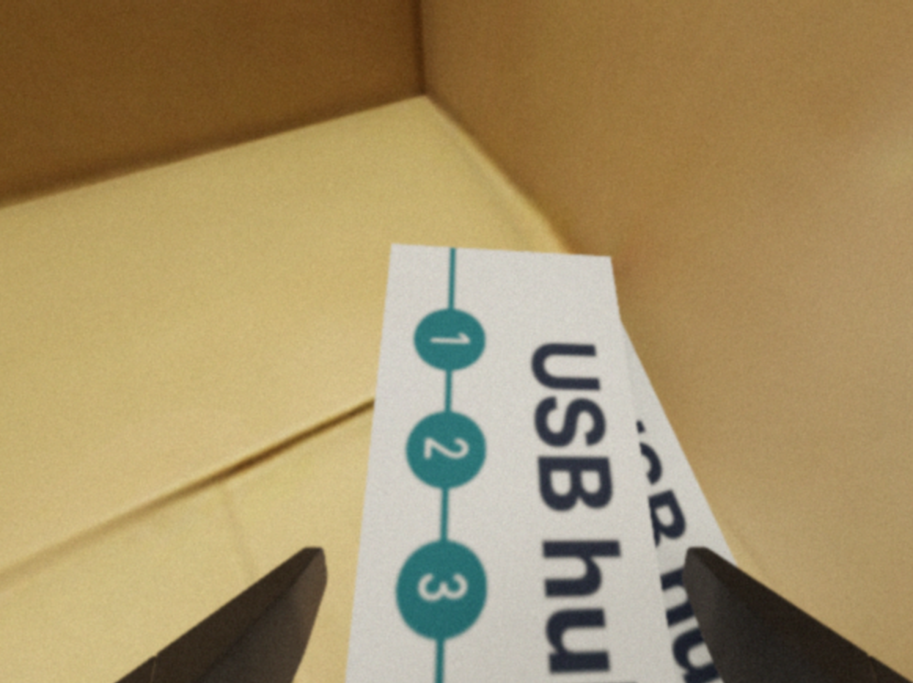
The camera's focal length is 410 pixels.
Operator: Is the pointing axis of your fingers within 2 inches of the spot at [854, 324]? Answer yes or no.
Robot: No
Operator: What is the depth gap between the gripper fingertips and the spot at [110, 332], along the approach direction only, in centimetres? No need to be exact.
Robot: 8 centimetres
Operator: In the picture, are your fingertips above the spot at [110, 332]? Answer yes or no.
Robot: No
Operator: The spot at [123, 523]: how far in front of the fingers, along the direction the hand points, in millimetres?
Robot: 34 millimetres
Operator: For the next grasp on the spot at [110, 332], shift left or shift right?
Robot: Left
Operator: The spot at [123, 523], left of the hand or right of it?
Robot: Left
